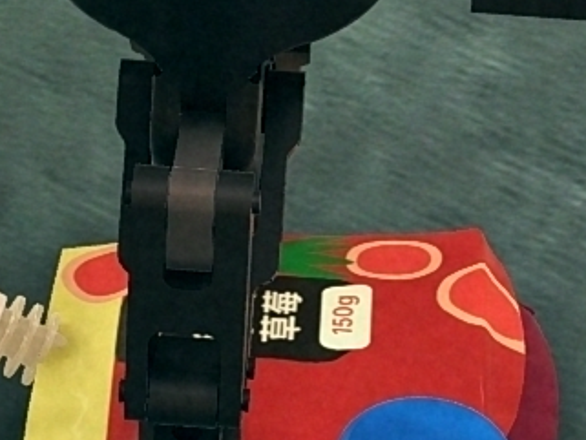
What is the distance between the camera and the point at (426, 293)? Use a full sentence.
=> In this image, the depth of the point at (426, 293) is roughly 908 mm.
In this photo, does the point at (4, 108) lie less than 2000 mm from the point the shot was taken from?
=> Yep
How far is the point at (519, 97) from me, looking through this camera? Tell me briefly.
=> The camera depth at the point at (519, 97) is 1021 mm.
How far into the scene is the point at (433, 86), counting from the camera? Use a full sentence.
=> From the lens, the point at (433, 86) is about 1023 mm away.
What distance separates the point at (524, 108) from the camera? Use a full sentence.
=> Relative to the camera, the point at (524, 108) sits at a depth of 1017 mm.
